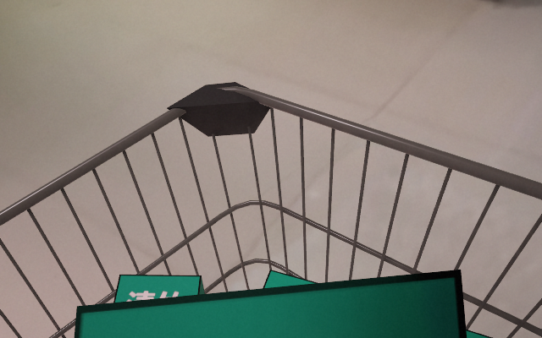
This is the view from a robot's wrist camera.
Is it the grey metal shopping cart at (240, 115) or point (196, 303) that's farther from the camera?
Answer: grey metal shopping cart at (240, 115)
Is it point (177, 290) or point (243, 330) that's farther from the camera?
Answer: point (177, 290)
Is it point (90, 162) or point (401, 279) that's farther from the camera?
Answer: point (90, 162)
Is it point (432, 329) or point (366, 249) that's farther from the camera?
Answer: point (366, 249)
